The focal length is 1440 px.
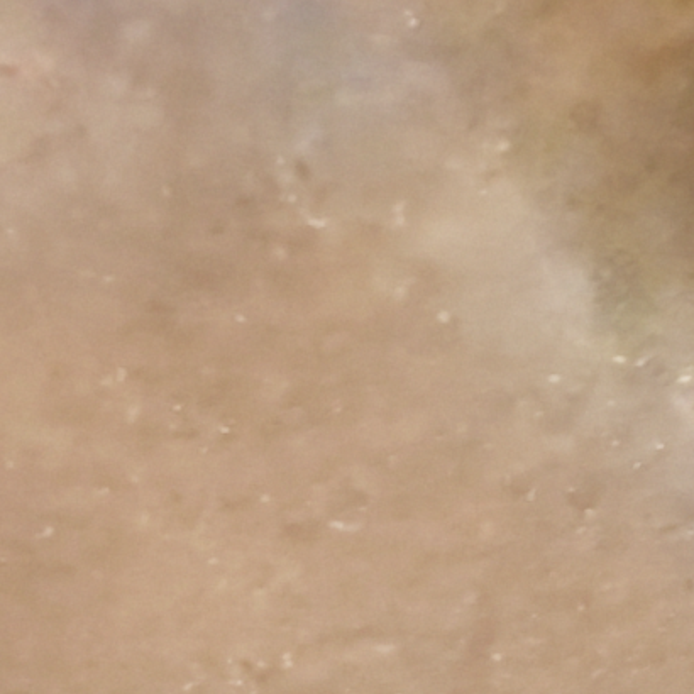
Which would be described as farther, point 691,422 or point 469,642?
point 469,642

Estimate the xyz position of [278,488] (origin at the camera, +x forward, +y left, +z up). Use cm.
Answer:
(146.3, 6.9, -14.3)

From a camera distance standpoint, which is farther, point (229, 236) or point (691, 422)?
point (691, 422)

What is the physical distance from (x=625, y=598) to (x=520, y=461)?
0.864 ft

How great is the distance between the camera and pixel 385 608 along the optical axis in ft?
5.214

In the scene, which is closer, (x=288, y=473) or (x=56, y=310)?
(x=56, y=310)

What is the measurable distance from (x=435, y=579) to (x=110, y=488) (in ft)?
1.237

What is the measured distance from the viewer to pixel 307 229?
128.7 centimetres

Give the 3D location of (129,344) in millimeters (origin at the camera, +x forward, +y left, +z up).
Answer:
(1334, 200, 2)

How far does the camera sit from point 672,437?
4.915ft

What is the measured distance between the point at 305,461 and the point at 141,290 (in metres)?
0.263

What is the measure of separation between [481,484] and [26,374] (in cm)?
47.9

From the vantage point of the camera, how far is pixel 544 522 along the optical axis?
60.82 inches

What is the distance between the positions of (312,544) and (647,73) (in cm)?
59.9

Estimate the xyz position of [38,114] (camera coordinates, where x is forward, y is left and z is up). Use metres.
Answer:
(1.187, 0.251, 0.190)

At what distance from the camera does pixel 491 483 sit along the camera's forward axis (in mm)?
1500

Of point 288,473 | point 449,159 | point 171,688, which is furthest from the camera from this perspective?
point 171,688

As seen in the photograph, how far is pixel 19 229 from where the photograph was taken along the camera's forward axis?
124.7 cm

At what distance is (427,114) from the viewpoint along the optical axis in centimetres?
123.5

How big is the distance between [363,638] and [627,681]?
346 mm

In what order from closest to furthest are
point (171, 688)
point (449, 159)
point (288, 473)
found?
point (449, 159) → point (288, 473) → point (171, 688)

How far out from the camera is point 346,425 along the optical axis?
142.7 centimetres

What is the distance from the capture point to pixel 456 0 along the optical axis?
1178 millimetres
